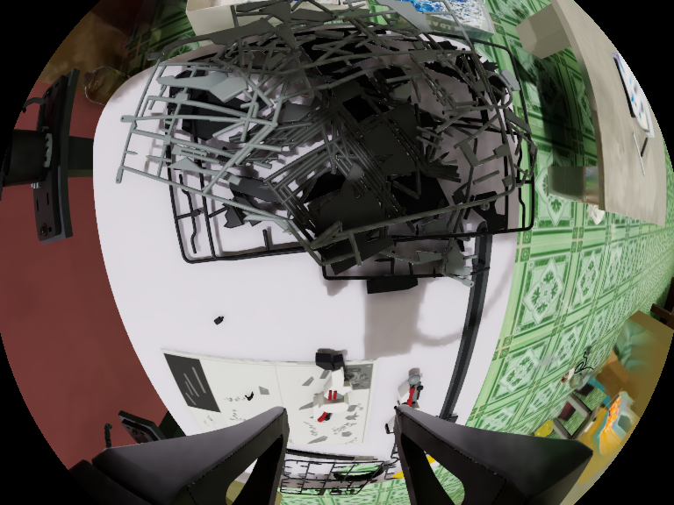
The gripper should point straight at the black parts runner @ column 321, row 493. How far must it move in each in-plane direction? Round it. Reply in plain English.
=> 0.03 m to the left and 0.34 m down to line up with the black parts runner @ column 321, row 493.
The gripper should point straight at the black runner @ column 234, row 222. How far must it move in each in-plane direction? Round it. Reply in plain English.
=> 0.07 m to the left and 0.09 m up to line up with the black runner @ column 234, row 222.
The gripper should point straight at the surface at column 129, row 208. How far must it move in each in-plane direction? Round it. Reply in plain English.
=> 0.18 m to the left and 0.11 m up to line up with the surface at column 129, row 208.
The gripper should point straight at the surface at column 115, row 138. How far must it move in each in-plane direction? Round it. Reply in plain English.
=> 0.20 m to the left and 0.17 m up to line up with the surface at column 115, row 138.
